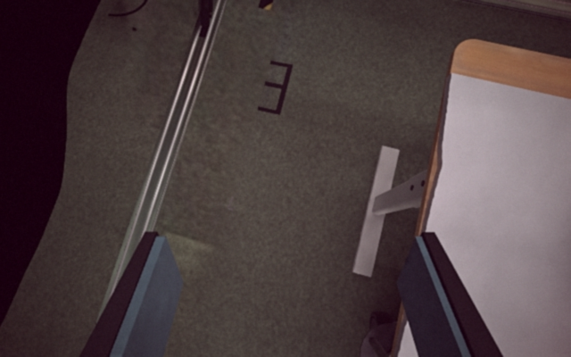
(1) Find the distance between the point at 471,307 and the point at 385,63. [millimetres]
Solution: 1192 millimeters
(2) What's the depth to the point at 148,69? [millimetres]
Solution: 1186 millimeters
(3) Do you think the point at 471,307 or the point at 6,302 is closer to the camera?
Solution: the point at 471,307
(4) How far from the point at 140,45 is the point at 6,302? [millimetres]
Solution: 989 millimeters
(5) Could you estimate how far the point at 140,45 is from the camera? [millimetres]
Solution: 1204 millimeters
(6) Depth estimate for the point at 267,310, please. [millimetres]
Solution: 1022 millimeters
